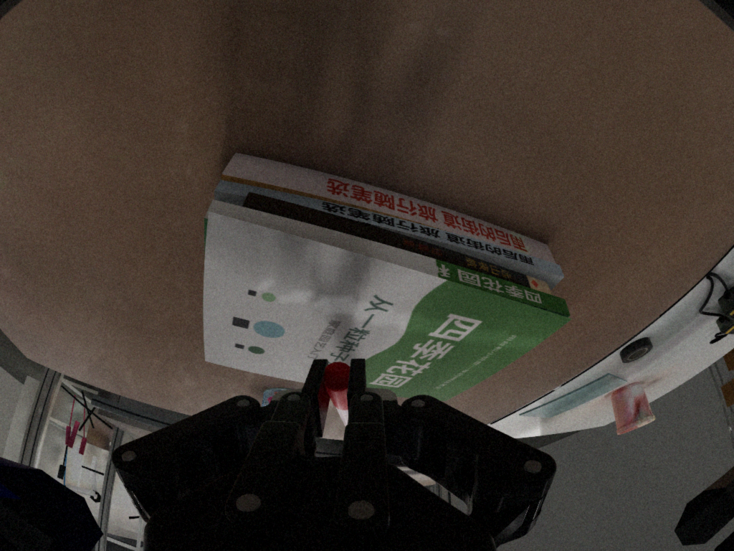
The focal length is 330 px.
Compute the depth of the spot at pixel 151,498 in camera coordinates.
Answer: About 6.3 centimeters from the camera.
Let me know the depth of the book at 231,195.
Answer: Looks like 15.8 centimeters.
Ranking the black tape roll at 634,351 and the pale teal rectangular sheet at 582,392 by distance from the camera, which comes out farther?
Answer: The pale teal rectangular sheet lies farther out.
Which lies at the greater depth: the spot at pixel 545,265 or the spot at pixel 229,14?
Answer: Looks like the spot at pixel 545,265.
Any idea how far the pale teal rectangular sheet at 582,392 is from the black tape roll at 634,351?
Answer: That's roughly 20.2 centimeters.
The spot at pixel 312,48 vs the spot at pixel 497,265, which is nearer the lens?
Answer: The spot at pixel 312,48 is closer.
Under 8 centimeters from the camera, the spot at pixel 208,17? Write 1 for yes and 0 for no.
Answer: 0
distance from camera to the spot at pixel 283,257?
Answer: I'd say 15.4 centimeters.
